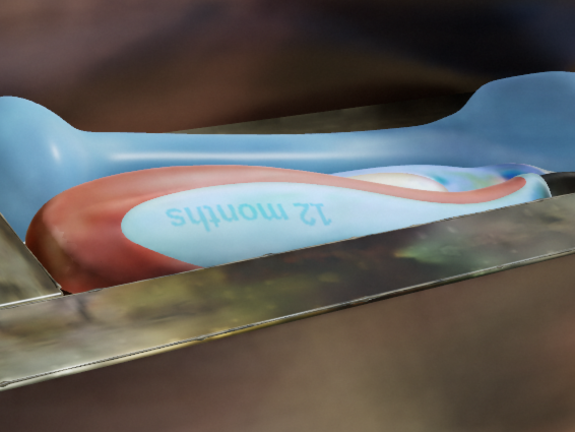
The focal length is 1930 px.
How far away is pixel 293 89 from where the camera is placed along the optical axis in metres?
0.296

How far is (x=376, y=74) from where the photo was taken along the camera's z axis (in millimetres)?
308

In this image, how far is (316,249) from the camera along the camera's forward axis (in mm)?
200

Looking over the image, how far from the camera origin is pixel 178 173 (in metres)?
0.235

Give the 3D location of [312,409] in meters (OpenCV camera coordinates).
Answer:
(0.003, 0.021, 0.207)

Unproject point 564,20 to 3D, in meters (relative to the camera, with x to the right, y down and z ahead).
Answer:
(0.048, -0.034, 0.334)

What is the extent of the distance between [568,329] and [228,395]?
0.060 m

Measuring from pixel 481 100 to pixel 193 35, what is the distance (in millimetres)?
68

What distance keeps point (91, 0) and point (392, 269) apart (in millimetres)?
70

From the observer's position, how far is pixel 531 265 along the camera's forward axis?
217mm

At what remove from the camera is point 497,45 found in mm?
326

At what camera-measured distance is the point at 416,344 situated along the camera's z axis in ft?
0.695

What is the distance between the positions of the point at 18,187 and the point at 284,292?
0.061 metres

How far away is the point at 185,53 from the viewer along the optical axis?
273 mm

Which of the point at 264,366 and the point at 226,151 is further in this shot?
the point at 226,151

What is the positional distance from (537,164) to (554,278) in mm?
89

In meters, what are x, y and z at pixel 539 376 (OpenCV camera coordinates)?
(0.032, 0.020, 0.242)

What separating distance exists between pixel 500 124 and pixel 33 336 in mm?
155

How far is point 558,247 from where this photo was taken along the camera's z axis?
22.1 cm
